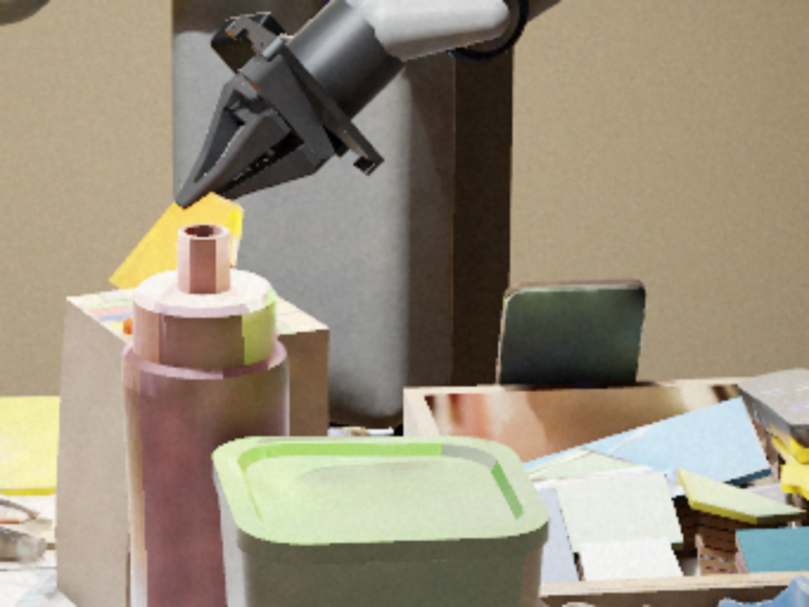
[INFO] sensor-to-black smartphone seen at 587,328 distance: 8 feet.
